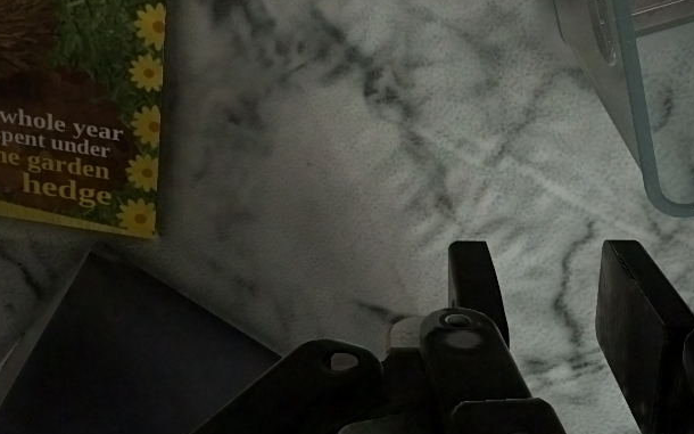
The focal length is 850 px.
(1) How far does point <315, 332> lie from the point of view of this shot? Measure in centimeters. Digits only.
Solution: 38.2
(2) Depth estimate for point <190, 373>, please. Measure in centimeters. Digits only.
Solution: 33.7
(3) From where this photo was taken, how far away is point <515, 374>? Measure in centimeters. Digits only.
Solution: 11.2
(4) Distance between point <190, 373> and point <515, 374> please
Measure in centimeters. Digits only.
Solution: 24.4
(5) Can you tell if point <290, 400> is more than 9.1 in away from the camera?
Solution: no
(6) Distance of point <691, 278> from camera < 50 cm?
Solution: yes
